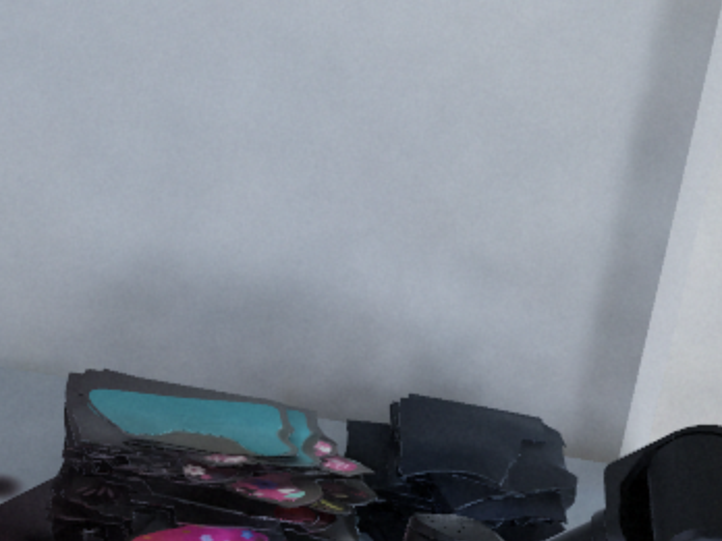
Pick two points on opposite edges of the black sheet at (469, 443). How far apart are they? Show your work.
True size ≈ 16.2 cm
Endpoints: (400, 437), (520, 448)
Size in the image = √((520 - 400)² + (448 - 437)²) = 121 px
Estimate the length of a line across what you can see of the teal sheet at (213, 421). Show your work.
True size ≈ 27.6 cm
Endpoints: (85, 399), (289, 435)
Size in the image = √((289 - 85)² + (435 - 399)²) = 207 px
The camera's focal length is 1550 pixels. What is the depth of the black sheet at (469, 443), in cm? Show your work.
Distance from the camera = focal length × true size / size in the image = 1550 × 16.2 / 121 = 207.5 cm
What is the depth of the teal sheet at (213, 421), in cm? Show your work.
Distance from the camera = focal length × true size / size in the image = 1550 × 27.6 / 207 = 206.7 cm
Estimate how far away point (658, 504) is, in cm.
123.9
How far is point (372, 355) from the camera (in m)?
2.34
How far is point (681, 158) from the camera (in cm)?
216.7
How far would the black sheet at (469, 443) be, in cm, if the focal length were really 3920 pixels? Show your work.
Distance from the camera = focal length × true size / size in the image = 3920 × 16.2 / 121 = 524.8 cm
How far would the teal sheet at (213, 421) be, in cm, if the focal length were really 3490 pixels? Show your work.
Distance from the camera = focal length × true size / size in the image = 3490 × 27.6 / 207 = 465.3 cm
